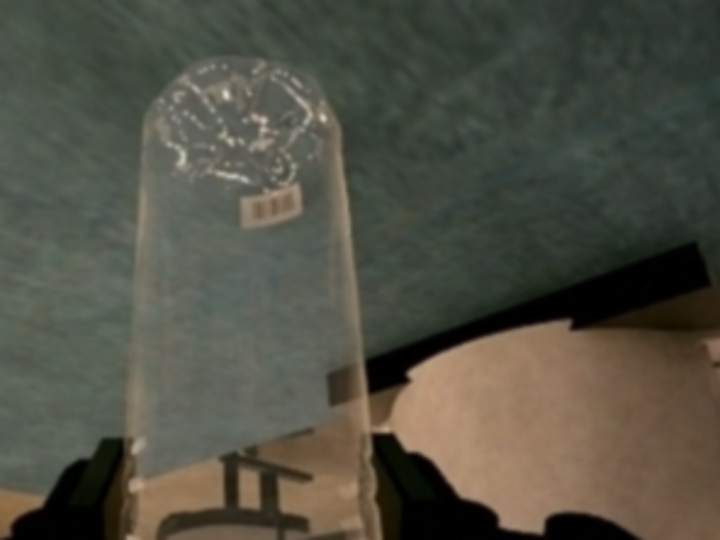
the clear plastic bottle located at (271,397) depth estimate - 12.1cm.
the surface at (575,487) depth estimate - 26.6cm.
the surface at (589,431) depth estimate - 27.5cm.
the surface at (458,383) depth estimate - 29.9cm.
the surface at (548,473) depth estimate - 27.0cm.
